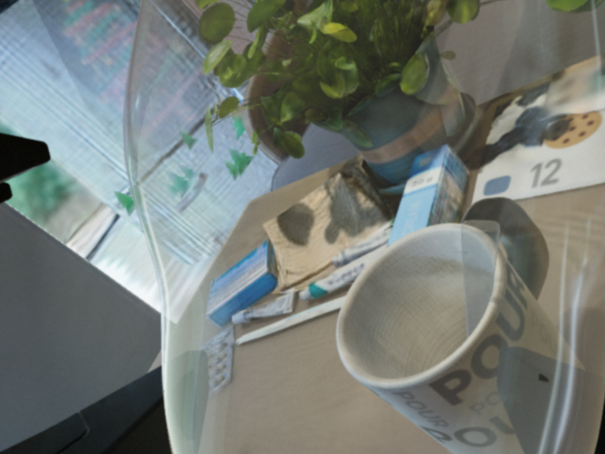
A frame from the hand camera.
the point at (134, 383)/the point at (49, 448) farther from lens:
The point at (134, 383).
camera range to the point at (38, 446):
0.063 metres.
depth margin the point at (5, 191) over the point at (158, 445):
0.269 metres.
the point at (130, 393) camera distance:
0.080 metres.
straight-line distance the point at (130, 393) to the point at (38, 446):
0.019 metres.
